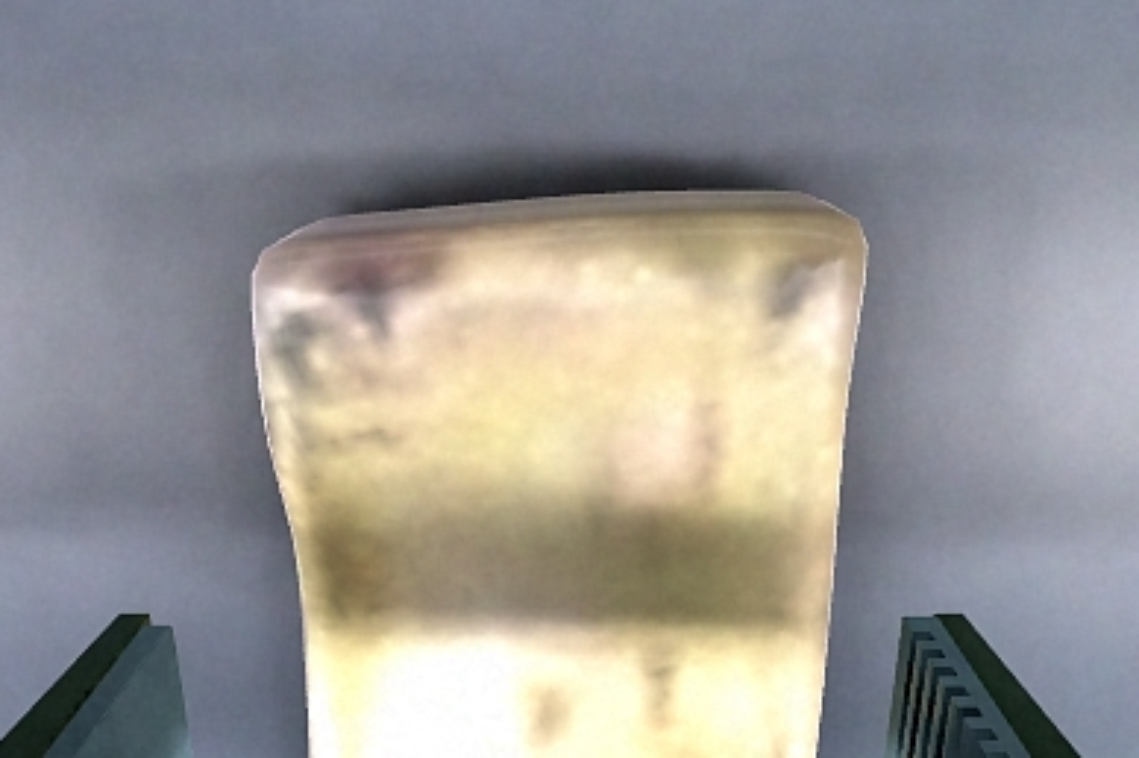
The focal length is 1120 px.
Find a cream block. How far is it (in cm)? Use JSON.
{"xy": [606, 633], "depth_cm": 15.0}
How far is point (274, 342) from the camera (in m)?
0.135
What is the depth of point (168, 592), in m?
0.177
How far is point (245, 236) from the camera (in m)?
0.156
